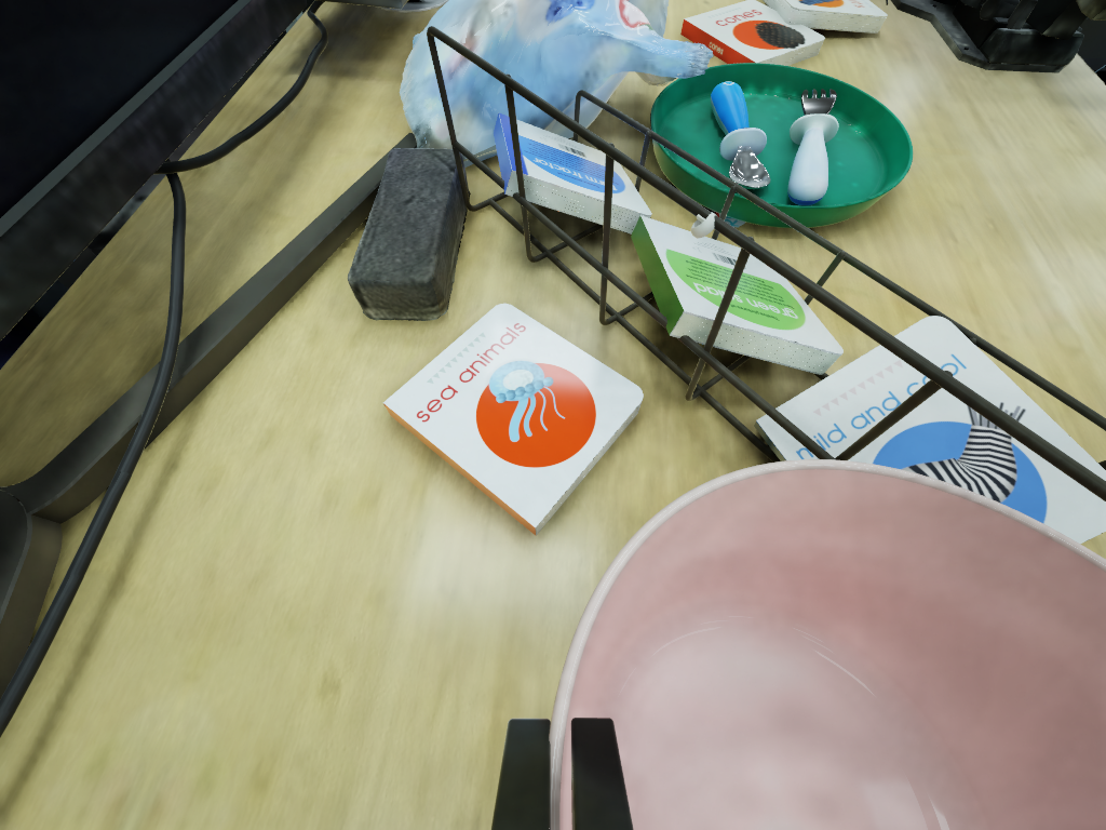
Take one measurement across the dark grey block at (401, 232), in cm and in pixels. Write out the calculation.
Real size ≈ 5.7 cm
Edges: (365, 225), (459, 243)
Size in the image = sqrt((459 - 365)^2 + (243 - 225)^2) = 96 px
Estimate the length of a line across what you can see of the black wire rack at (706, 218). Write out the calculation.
Real size ≈ 10.7 cm
Edges: (684, 394), (794, 220)
Size in the image = sqrt((794 - 684)^2 + (394 - 220)^2) = 206 px
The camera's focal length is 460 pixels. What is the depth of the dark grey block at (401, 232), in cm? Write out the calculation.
Distance from the camera = focal length * real size / size in the image = 460 * 5.7 / 96 = 27.3 cm
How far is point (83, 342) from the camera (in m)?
0.266
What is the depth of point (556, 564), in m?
0.205
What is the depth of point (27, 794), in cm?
16.5
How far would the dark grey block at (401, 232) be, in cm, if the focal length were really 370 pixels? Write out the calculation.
Distance from the camera = focal length * real size / size in the image = 370 * 5.7 / 96 = 22.0 cm
